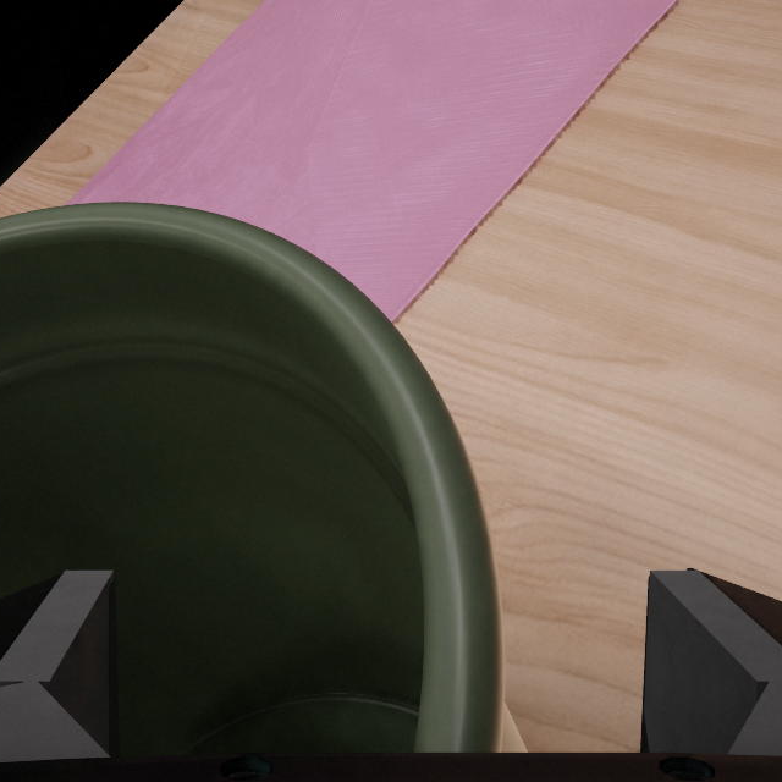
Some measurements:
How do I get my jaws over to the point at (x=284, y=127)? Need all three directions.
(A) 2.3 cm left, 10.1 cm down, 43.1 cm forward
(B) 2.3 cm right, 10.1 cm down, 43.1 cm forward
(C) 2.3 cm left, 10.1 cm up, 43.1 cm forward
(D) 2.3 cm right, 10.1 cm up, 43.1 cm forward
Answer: C
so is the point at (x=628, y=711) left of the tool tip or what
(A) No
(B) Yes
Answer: A
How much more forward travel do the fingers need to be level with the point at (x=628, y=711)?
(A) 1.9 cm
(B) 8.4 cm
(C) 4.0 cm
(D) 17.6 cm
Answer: D
